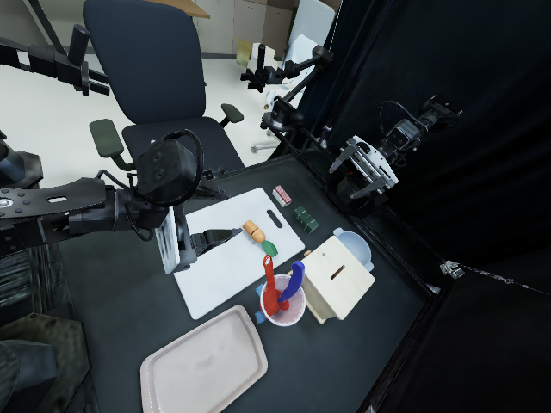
real distance the orange carrot near 266,243 to the tray near 219,354: 27cm
the red cup near 297,310 range from camera: 41cm
depth of the red knife near 269,310: 43cm
real distance the wooden box near 331,291 to the red knife near 269,310: 15cm
